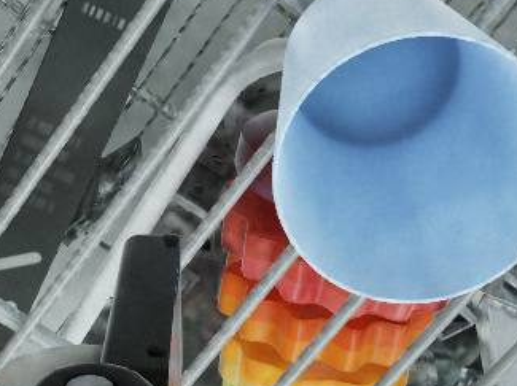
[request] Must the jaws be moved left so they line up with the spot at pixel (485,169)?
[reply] no
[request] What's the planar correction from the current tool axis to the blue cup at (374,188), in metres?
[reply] right by 0.001, down by 0.017
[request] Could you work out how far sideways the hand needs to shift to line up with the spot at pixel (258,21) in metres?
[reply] left by 0.023
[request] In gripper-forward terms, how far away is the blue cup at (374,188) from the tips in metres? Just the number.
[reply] 0.079
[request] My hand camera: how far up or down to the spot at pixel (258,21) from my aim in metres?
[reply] up by 0.011
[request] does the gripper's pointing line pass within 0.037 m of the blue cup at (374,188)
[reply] yes
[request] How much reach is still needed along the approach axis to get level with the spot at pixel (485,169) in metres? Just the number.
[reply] 0.066
